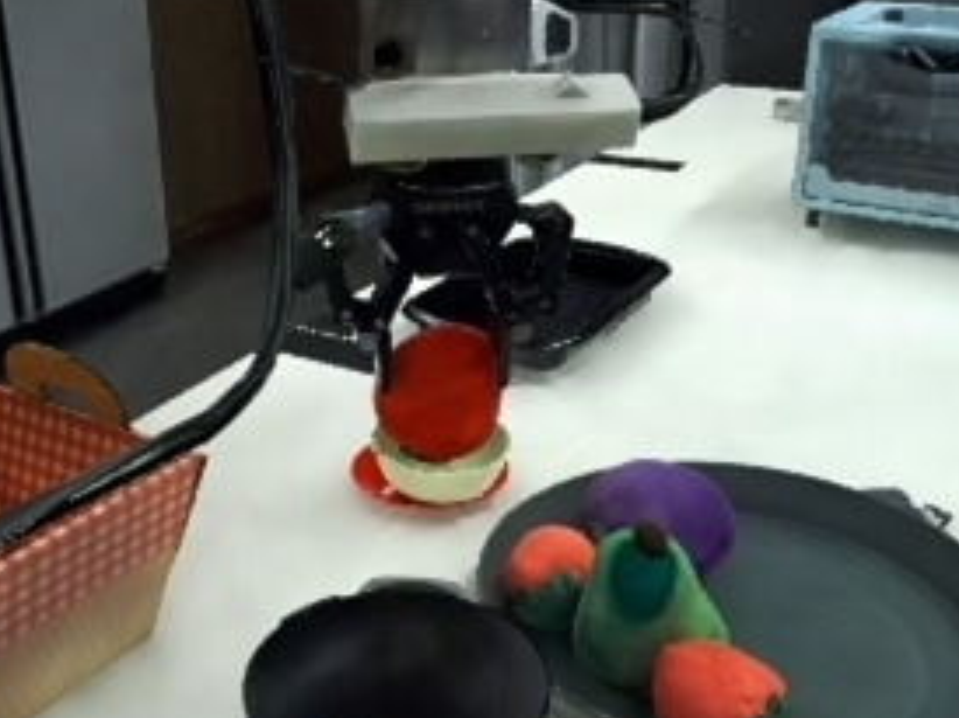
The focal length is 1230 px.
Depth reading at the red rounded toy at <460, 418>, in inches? I'd estimate 26.7 inches.
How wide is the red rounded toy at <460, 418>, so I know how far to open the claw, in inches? Roughly 2.8 inches.
